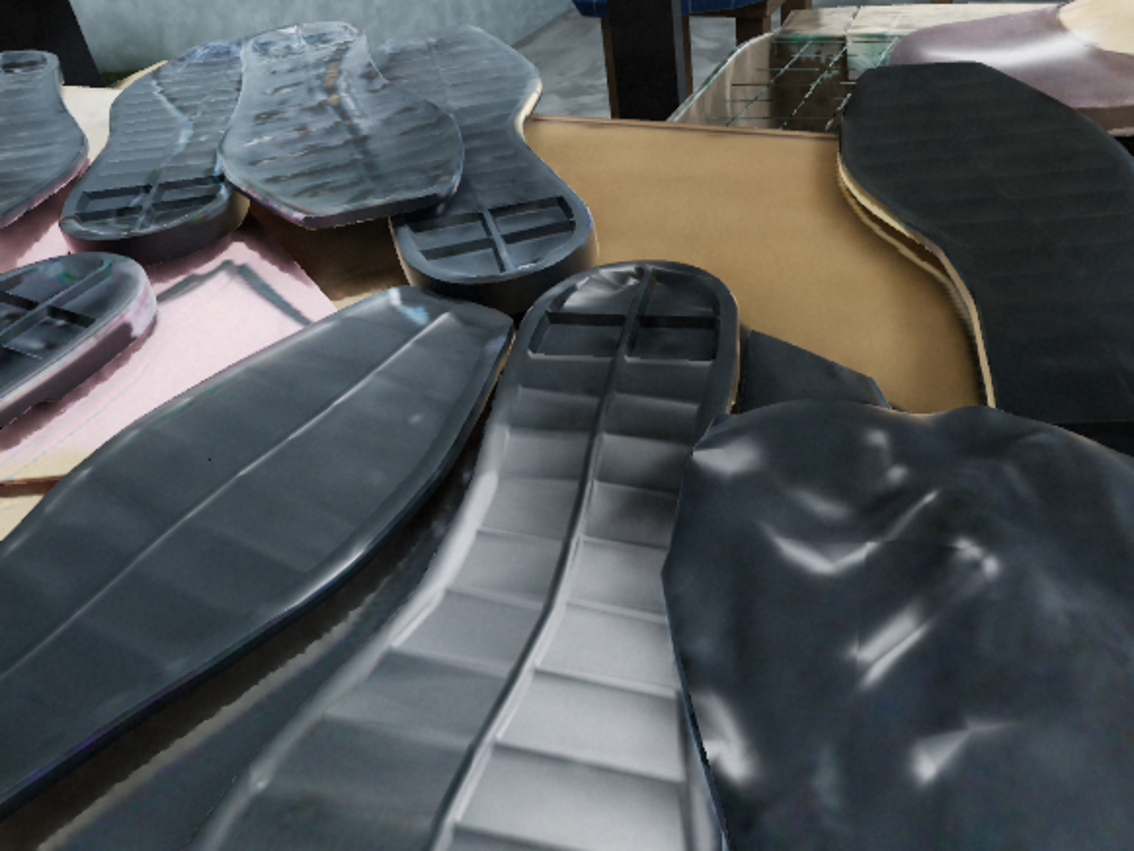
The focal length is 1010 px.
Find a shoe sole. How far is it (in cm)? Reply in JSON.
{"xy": [291, 139], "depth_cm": 33.5}
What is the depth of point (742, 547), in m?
0.154
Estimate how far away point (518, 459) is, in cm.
19.7
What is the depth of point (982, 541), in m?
0.144
